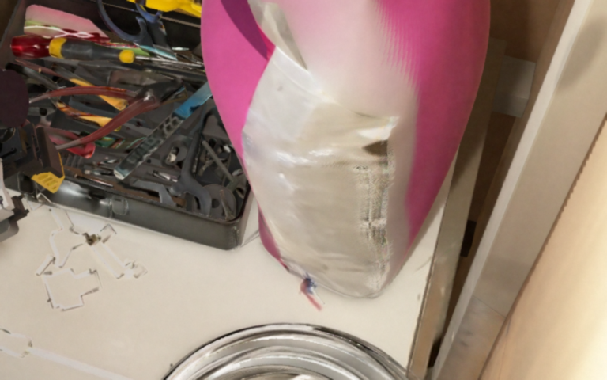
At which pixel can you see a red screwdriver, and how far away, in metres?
(35,47), 1.996 metres

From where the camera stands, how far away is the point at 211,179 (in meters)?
1.948

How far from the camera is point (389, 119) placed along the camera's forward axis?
1.592m

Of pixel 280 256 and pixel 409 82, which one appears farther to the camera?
pixel 280 256

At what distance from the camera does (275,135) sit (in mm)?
1602

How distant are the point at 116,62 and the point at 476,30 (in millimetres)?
541

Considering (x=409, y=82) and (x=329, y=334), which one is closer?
(x=409, y=82)

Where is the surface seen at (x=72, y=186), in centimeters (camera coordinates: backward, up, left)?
(-190.0, 0.4, 28.2)

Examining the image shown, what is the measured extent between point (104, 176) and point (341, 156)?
451 mm

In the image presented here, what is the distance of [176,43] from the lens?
79.79 inches

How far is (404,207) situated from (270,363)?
25.0 centimetres

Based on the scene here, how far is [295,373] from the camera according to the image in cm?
185.1

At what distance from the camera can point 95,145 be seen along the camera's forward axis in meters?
1.944

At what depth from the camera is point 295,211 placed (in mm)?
1727

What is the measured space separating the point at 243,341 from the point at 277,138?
368 millimetres

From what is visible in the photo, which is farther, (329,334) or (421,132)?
(329,334)

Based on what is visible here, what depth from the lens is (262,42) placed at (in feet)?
5.103

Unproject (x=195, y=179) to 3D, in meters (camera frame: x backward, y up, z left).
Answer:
(-1.957, 0.013, 0.135)

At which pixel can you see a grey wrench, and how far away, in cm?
(189,165), 193.6 cm
